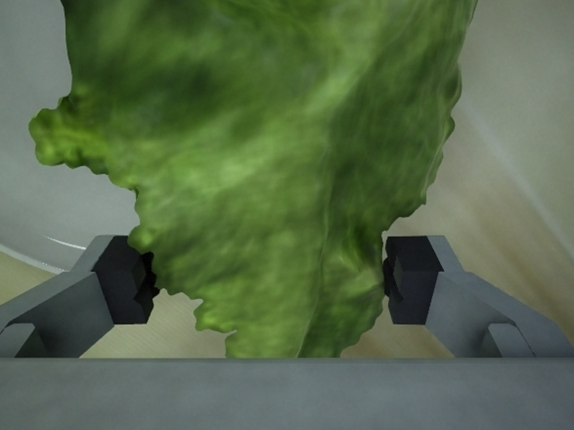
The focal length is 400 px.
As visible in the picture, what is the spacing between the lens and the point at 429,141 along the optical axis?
9.4 centimetres

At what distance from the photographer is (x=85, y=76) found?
3.31 inches

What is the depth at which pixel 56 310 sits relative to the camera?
0.283ft

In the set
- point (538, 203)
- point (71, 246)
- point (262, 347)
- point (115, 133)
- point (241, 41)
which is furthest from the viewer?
point (538, 203)

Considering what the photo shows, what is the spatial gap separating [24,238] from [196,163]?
0.347ft

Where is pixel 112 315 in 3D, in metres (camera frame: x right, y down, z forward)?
(-0.044, 0.025, 0.100)

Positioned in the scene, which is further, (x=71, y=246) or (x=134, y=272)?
(x=71, y=246)

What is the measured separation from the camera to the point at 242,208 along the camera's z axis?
0.279 ft

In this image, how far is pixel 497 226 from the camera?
183mm

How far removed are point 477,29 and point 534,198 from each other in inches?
3.13

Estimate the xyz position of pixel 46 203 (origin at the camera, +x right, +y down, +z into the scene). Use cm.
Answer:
(-9.3, -0.4, 15.6)

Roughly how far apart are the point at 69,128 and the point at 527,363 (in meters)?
0.099

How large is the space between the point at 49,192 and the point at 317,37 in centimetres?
13.2

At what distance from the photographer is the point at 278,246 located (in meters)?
0.090

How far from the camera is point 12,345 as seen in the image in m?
0.073

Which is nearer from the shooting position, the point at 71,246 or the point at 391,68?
the point at 391,68

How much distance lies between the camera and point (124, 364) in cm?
6.1

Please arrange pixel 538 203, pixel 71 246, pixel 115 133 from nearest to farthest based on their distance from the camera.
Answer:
pixel 115 133
pixel 71 246
pixel 538 203

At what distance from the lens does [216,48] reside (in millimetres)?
68

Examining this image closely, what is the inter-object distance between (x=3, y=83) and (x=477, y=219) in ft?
0.655

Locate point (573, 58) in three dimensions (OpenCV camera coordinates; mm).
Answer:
(116, -63, 159)

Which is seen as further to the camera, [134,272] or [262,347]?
[262,347]
